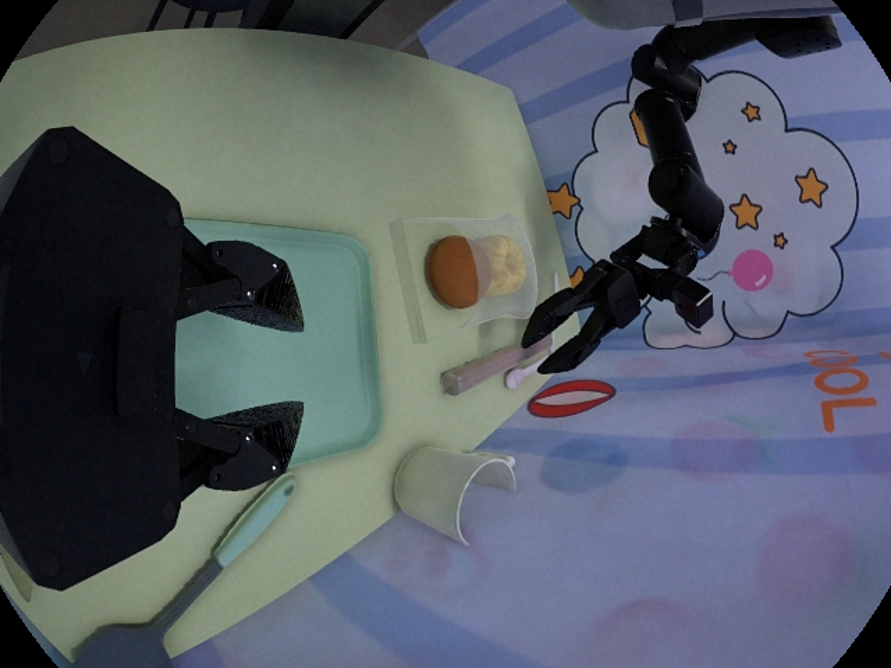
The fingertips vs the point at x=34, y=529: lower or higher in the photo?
higher
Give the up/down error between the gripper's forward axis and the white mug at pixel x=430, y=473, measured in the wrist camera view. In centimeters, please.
down: 11.1 cm
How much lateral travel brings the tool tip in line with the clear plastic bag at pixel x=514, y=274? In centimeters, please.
right: 16.7 cm
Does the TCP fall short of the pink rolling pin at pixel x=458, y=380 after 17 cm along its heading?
yes
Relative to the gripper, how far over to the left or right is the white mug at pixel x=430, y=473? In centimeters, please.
right: 6.5 cm
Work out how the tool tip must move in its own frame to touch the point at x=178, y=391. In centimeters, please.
left: 13.1 cm, then down: 2.4 cm, then forward: 3.3 cm
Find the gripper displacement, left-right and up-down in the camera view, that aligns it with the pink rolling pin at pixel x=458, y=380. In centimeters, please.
right: 9.4 cm, then down: 1.6 cm
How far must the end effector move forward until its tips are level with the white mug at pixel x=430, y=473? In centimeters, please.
16.8 cm
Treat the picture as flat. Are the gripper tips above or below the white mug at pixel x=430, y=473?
above
